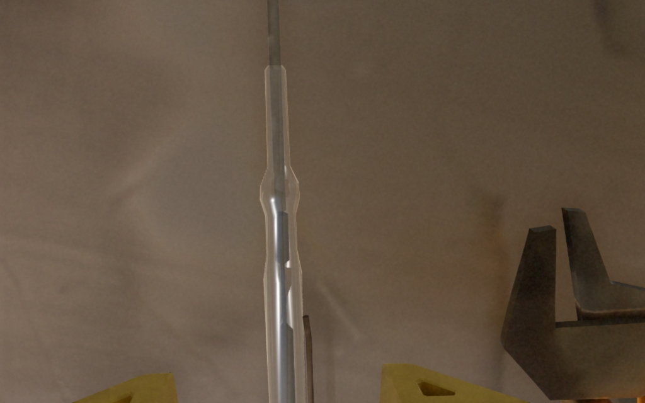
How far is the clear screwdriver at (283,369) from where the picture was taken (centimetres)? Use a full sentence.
The distance between the lens and the clear screwdriver at (283,369) is 13.0 cm.
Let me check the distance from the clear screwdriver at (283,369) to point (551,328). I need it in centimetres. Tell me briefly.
Straight-line distance, the clear screwdriver at (283,369) to point (551,328): 6.4 cm.
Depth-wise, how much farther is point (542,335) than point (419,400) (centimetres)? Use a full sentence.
Subtracting the depth of point (419,400) from that of point (542,335) gives 5.3 cm.
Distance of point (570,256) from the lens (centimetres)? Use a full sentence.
The distance between the camera and point (570,256) comes out to 13.2 cm.
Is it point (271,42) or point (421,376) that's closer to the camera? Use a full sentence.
Comparing point (271,42) and point (421,376), the smaller distance from the camera belongs to point (421,376).
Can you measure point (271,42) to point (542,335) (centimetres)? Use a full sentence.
Measured point to point, point (271,42) and point (542,335) are 9.2 cm apart.
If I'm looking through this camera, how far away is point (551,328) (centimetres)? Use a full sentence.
The distance between the lens and point (551,328) is 13.0 cm.
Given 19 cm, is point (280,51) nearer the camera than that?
yes
